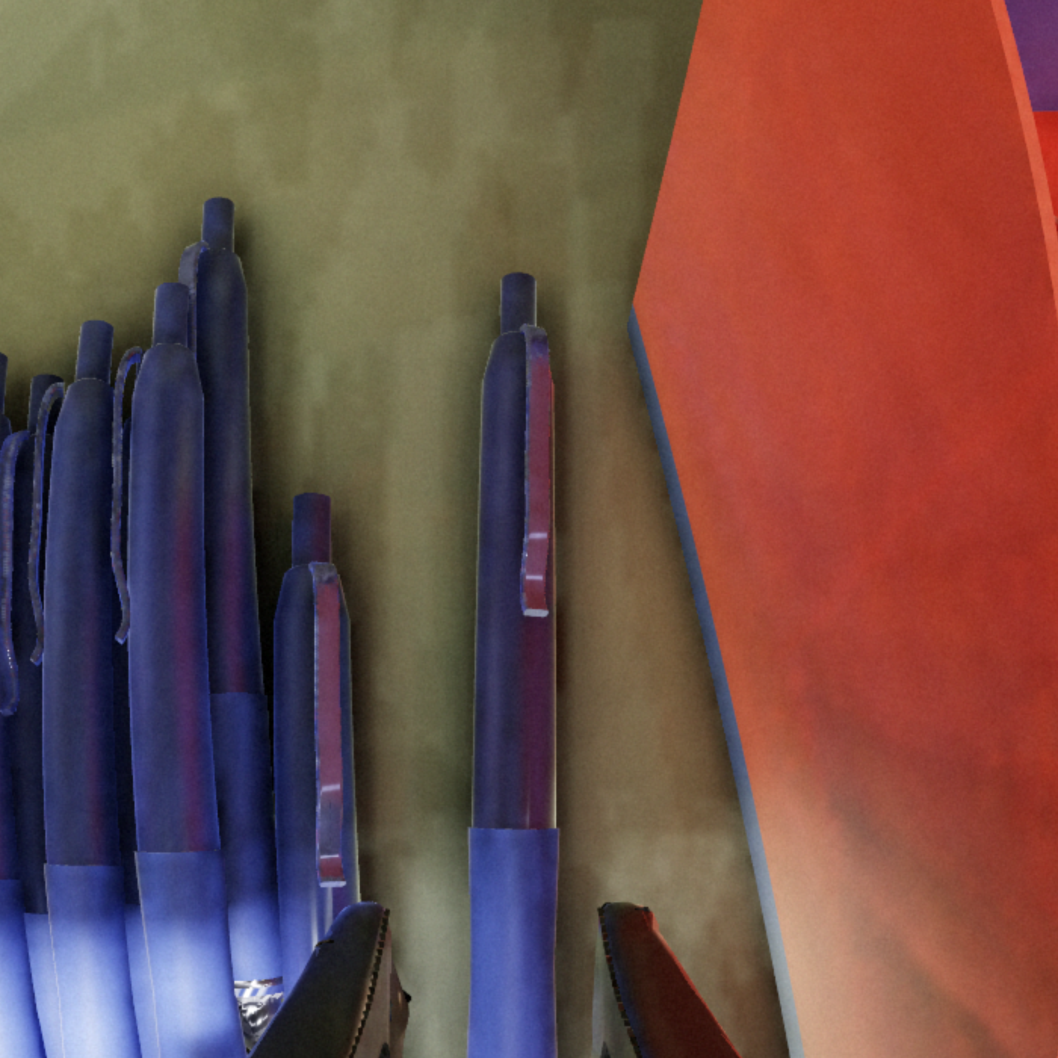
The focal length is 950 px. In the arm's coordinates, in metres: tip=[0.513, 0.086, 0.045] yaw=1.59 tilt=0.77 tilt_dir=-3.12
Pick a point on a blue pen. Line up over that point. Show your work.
Blue pen: pixel (516, 742)
Where the gripper would land: (496, 912)
Error right in the picture ≈ 0.003 m
Error up in the picture ≈ 0.024 m
Picture right, in the arm's axes = (cos(yaw), sin(yaw)) = (cos(1.59), sin(1.59)) = (-0.019, 1.000)
Picture up, in the arm's axes = (-sin(yaw), cos(yaw)) = (-1.000, -0.019)
Move = error right · picture right + error up · picture up = 0.003 · (-0.019, 1.000) + 0.024 · (-1.000, -0.019) = (-0.024, 0.003) m
Goal = tip + move = (0.513, 0.086) + (-0.024, 0.003) = (0.489, 0.089) m
Length of the move = √((-0.024)² + 0.003²) = 0.024 m
Lined up already (within 0.02 m)? 0.024 ≥ 0.02, so no
